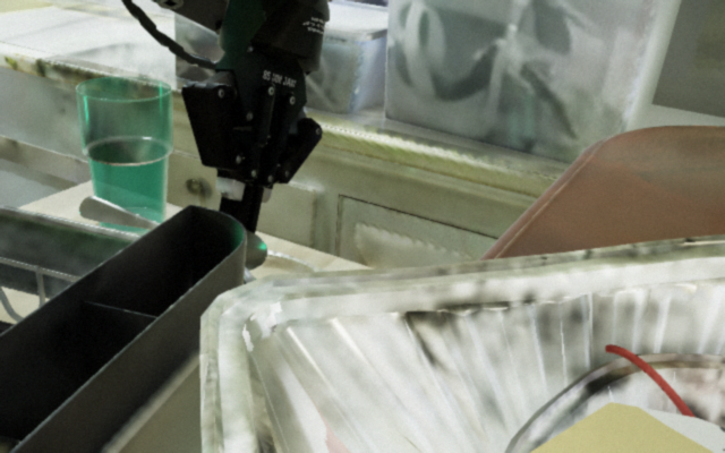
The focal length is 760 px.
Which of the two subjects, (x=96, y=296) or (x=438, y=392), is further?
(x=96, y=296)

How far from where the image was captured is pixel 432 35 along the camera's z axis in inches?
43.82

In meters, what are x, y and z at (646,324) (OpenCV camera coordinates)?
(0.091, 0.031, 0.243)

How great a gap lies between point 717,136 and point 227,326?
0.556 metres

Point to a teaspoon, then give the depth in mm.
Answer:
(100, 208), 571 mm

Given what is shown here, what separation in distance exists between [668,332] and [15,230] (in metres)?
0.421

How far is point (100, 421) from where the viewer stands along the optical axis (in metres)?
0.299

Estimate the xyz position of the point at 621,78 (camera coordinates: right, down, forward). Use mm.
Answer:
(338, -193, 992)

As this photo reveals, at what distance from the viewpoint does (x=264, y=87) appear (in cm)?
51.0

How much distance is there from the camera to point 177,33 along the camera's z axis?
1318mm

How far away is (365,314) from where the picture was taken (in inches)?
8.70

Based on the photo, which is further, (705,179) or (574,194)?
(705,179)

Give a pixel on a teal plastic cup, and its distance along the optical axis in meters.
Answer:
(138, 171), 0.705 meters

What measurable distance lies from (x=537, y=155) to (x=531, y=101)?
0.261 ft

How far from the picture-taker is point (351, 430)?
21.9 cm

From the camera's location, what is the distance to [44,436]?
0.263 m

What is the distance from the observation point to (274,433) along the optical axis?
0.590 feet

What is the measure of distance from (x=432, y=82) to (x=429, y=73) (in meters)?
0.014

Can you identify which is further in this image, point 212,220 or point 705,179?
point 705,179
